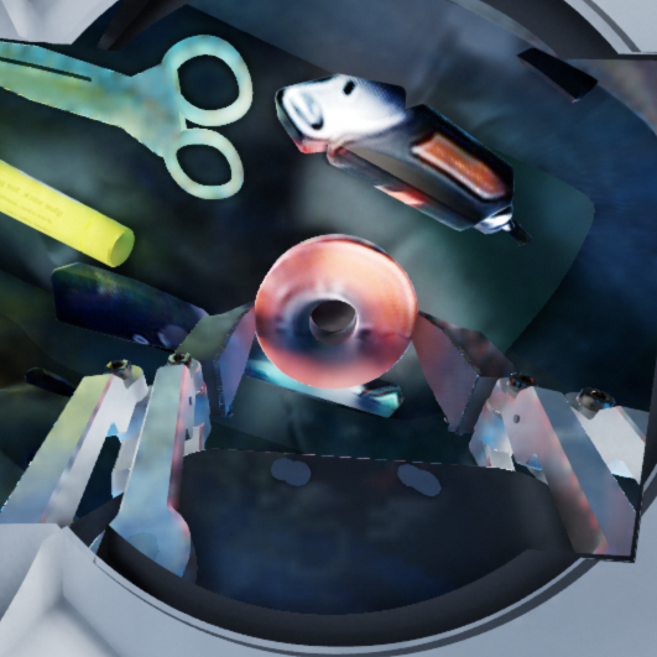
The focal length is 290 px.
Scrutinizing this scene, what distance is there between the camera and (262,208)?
16.7cm

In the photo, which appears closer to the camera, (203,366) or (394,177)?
(203,366)

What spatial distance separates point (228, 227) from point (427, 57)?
120 mm

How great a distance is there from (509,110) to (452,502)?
16.6 cm

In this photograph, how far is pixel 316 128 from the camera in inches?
5.27

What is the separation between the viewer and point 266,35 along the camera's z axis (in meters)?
0.13

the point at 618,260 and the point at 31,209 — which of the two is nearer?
the point at 31,209

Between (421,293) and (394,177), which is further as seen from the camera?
(421,293)

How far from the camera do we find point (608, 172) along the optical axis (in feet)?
0.52

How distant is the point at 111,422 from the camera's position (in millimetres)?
48

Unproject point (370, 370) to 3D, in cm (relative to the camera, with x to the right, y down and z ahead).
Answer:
(1.5, 2.0, 13.3)

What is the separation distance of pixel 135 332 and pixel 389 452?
19.1 cm

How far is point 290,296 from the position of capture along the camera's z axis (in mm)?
116

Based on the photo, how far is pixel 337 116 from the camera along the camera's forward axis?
134 mm

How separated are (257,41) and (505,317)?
0.689 ft

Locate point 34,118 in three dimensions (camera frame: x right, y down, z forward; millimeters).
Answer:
(-159, -111, 137)

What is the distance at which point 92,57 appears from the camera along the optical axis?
5.14 inches
